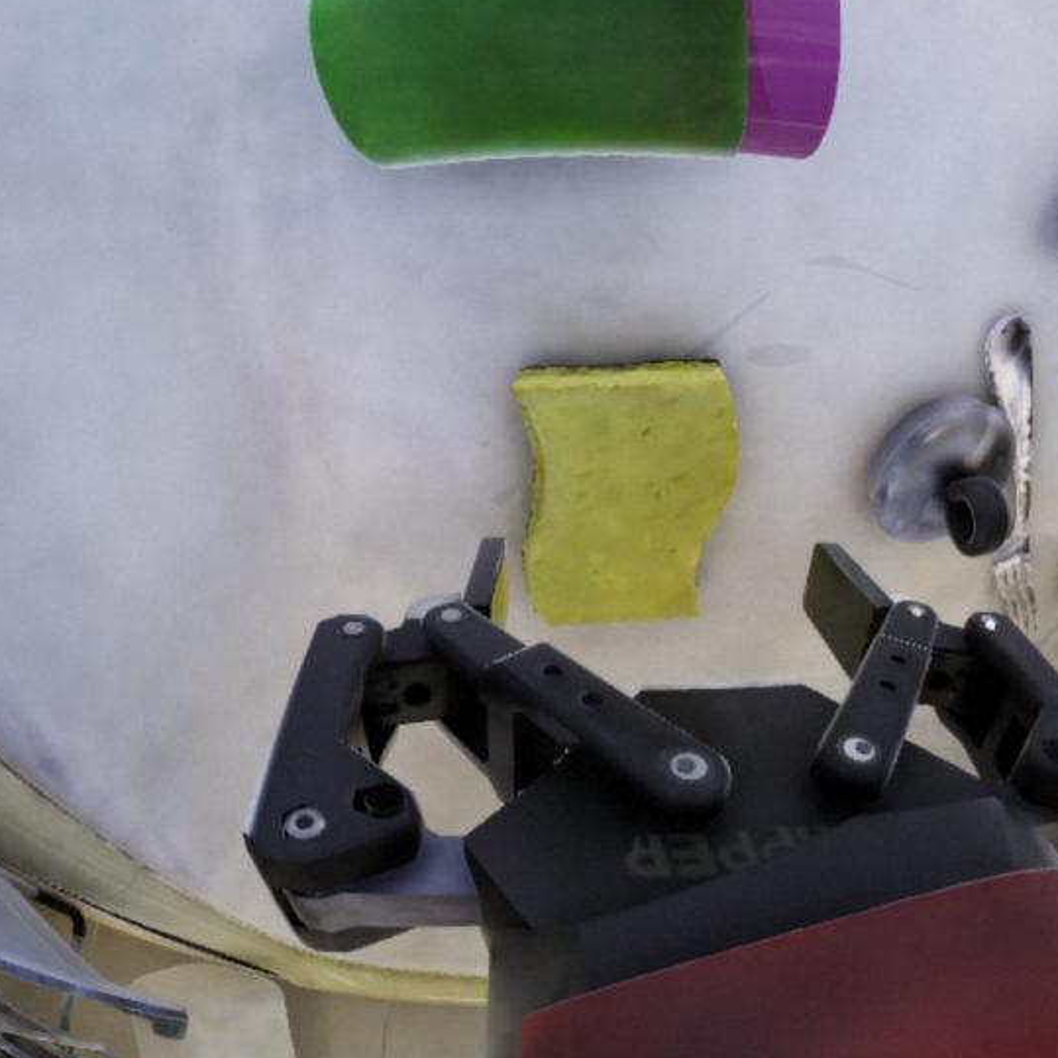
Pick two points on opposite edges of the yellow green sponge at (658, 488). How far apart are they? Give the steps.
Physical span ≈ 7.2 cm
Endpoints: (532, 497), (733, 484)
Apparent span = √((733 - 532)² + (497 - 484)²) = 201 px
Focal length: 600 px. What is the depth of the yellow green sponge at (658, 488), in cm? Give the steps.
Distance = focal length × physical span / apparent span = 600 × 7.2 / 201 = 21.5 cm
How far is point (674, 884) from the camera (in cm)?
6.1
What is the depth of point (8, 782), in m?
0.087
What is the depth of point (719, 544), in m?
0.258
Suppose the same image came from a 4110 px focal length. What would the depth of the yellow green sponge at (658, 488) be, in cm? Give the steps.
Distance = focal length × physical span / apparent span = 4110 × 7.2 / 201 = 147.2 cm
